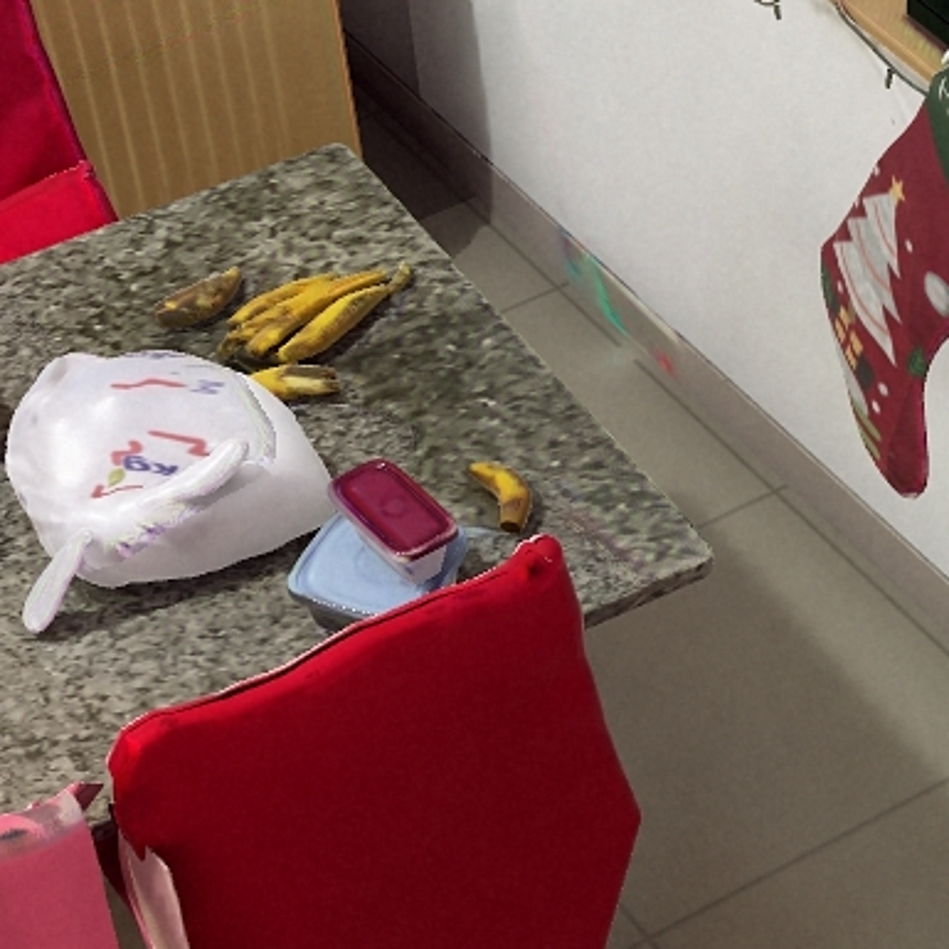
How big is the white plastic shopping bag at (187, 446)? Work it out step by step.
Actual span ≈ 23.9 cm
Opposite edges: (19, 505), (290, 410)
Span in pixels = √((290 − 19)² + (505 − 410)²) = 287 px
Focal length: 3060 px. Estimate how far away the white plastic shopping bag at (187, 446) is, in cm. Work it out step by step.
Depth = focal length × actual span ÷ span in pixels = 3060 × 23.9 ÷ 287 = 254.8 cm
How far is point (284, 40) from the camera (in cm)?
361.5
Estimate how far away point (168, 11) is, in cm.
351.0
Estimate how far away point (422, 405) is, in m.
2.71
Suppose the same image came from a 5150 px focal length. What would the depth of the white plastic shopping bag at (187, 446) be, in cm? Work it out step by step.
Depth = focal length × actual span ÷ span in pixels = 5150 × 23.9 ÷ 287 = 428.9 cm
